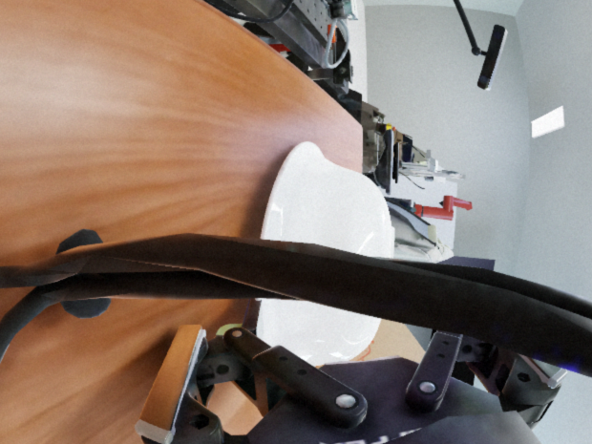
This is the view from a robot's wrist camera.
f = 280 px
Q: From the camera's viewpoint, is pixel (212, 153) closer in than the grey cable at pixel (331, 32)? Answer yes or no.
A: yes
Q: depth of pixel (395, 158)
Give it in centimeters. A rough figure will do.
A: That's 139 centimeters.
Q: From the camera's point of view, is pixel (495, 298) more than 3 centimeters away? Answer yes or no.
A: no
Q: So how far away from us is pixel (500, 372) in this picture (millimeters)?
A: It's 83 millimeters away.
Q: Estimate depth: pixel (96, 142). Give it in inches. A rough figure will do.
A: I'd say 3 inches.
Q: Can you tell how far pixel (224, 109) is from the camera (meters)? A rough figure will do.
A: It's 0.13 meters away.
